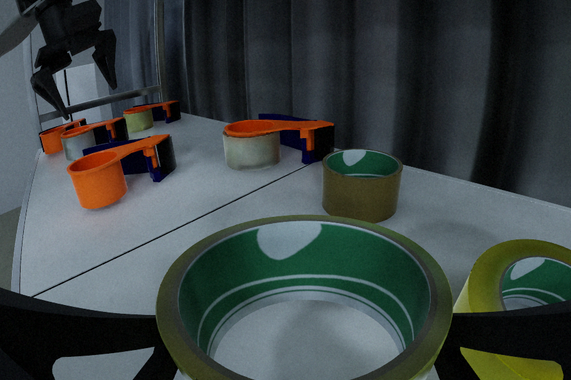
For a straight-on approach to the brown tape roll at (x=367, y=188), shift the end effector 52 millimeters right and 56 millimeters up.
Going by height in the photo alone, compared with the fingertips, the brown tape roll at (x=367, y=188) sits higher.
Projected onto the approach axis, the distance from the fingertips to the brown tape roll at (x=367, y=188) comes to 159 millimeters.
